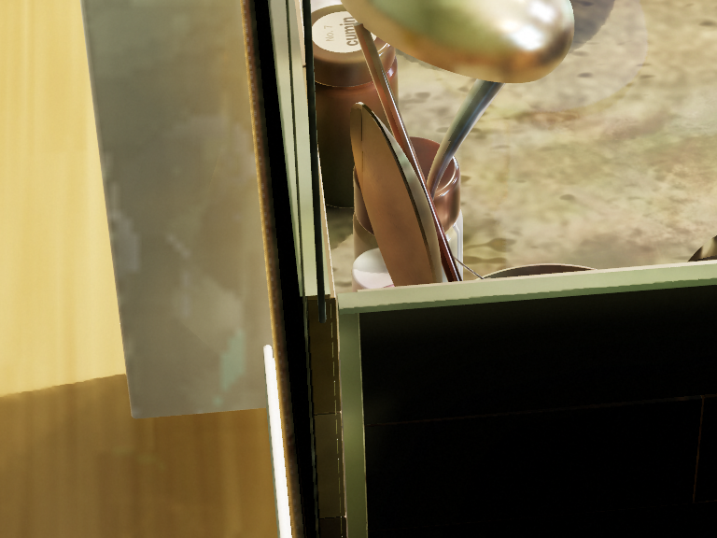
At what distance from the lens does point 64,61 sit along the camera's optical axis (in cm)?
281.4

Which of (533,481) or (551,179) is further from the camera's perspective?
(551,179)

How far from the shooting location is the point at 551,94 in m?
1.292

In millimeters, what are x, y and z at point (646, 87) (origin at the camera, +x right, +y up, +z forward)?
(144, 91, 1294)

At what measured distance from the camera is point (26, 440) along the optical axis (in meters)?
2.394

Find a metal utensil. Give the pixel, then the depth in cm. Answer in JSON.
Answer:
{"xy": [468, 117], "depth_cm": 90.6}

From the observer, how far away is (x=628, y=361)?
30.89 inches

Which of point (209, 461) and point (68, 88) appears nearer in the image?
point (209, 461)

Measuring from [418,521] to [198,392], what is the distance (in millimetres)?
1577

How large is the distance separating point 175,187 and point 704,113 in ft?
3.282

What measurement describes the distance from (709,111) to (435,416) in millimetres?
524

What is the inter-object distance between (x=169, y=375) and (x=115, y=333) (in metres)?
0.141

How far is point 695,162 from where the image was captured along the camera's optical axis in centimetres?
125.0

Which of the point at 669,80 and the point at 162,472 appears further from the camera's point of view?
the point at 162,472

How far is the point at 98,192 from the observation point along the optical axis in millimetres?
2650

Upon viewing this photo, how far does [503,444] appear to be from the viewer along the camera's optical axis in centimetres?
80.3

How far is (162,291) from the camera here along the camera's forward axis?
7.555 feet

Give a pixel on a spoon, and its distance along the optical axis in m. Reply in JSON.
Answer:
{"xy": [391, 168], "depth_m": 0.842}

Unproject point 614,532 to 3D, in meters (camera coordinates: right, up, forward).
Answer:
(0.083, -0.086, 0.838)
